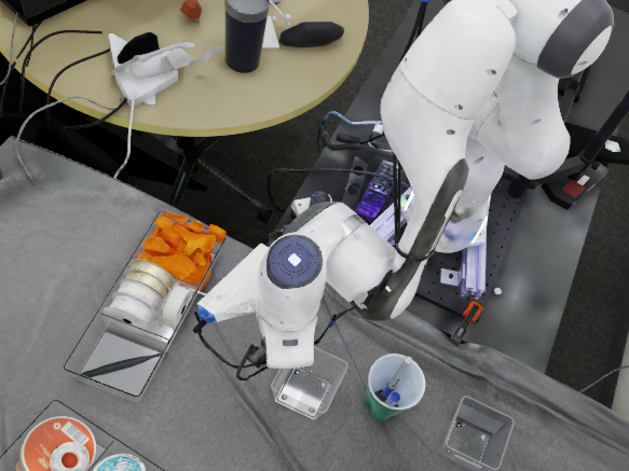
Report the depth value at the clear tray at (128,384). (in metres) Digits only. 1.23
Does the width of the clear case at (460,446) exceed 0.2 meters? No.
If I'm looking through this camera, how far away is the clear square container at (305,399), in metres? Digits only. 1.29
